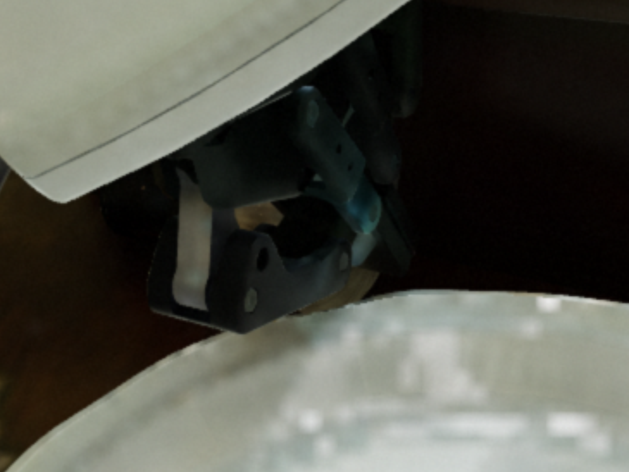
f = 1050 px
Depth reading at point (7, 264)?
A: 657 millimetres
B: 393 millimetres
B
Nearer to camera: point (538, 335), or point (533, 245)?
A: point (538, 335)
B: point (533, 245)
A
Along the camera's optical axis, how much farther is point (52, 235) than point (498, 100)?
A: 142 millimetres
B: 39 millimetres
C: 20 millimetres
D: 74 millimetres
D
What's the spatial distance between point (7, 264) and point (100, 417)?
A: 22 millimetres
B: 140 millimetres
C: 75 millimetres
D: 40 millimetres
B
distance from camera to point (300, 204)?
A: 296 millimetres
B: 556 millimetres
A
